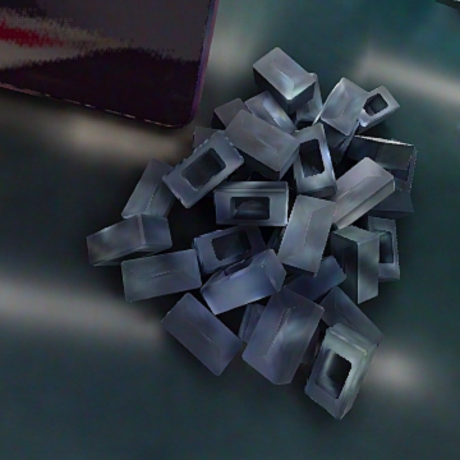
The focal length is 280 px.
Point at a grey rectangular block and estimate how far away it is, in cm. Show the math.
Position in the image: (340, 359)
Edge pixels: (322, 407), (354, 331)
Span in the image = √((354 − 322)² + (407 − 331)²) = 82 px
Actual span ≈ 2.1 cm
Depth = focal length × actual span / span in the image = 280 × 2.1 / 82 = 7.2 cm
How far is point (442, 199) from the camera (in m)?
0.11
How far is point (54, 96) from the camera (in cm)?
8.4
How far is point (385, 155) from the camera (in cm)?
8.3
